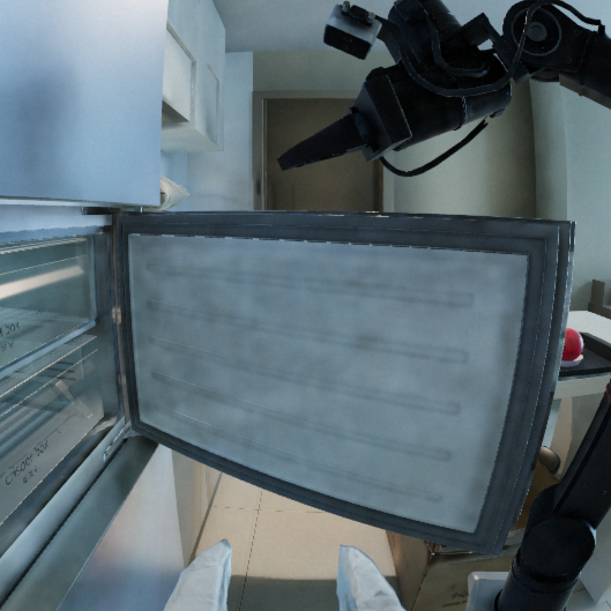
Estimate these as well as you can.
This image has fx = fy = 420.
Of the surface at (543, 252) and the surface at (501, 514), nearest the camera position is the surface at (543, 252).
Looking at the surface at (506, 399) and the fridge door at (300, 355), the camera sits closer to the surface at (506, 399).
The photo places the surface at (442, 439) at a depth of 39 cm.
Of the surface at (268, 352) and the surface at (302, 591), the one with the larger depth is the surface at (302, 591).
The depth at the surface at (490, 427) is 37 cm.
